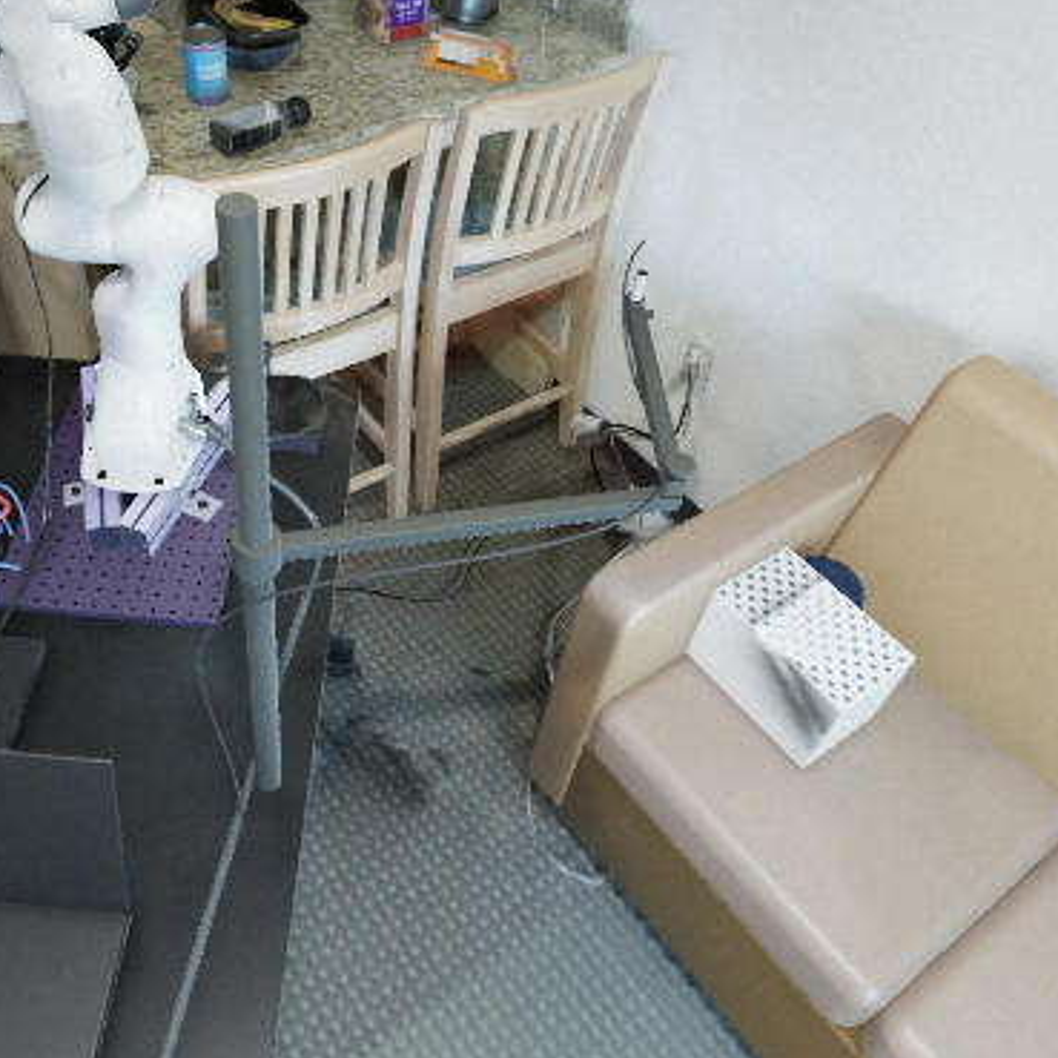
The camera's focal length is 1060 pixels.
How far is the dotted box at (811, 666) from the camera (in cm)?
156.0
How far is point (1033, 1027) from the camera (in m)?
1.367
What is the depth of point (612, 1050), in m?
1.751
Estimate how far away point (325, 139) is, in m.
1.823
